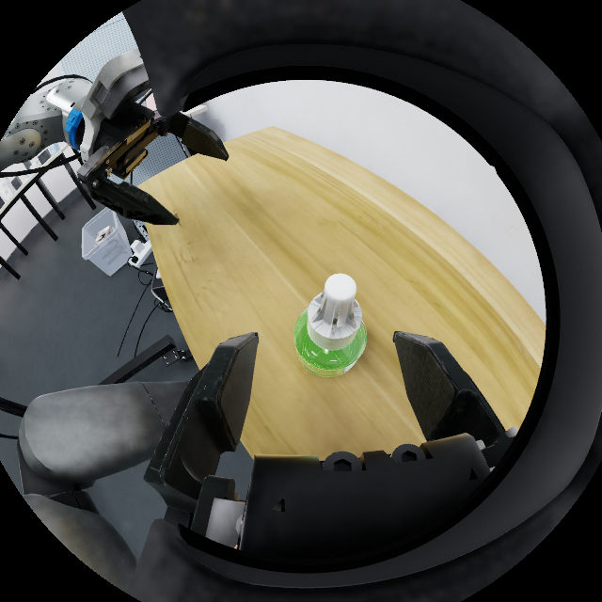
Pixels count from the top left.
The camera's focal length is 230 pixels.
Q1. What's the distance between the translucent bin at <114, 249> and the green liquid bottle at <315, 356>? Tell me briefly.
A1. Somewhere around 138.7 centimeters.

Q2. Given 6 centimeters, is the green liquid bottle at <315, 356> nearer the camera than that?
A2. no

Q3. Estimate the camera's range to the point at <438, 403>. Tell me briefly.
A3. Roughly 6.2 centimeters.

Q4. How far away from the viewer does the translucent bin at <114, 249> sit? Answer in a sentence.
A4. It's 98.9 centimeters away.

